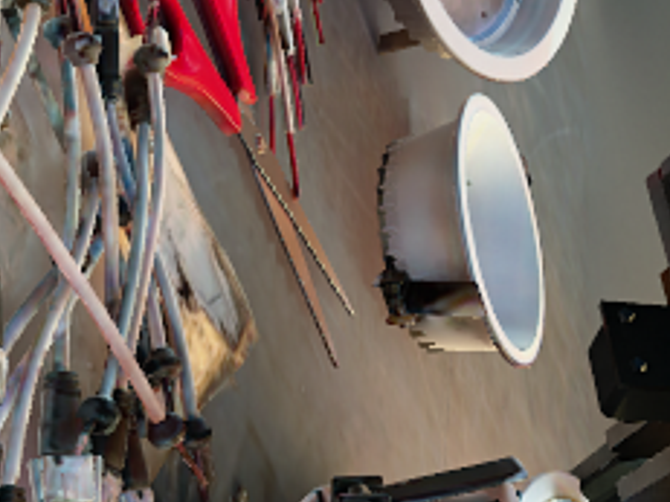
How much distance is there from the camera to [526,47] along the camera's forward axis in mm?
685

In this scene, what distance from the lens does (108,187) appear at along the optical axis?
37.9 centimetres

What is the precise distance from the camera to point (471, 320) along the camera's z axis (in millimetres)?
619

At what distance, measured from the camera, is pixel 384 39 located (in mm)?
681

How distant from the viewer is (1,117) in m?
0.348
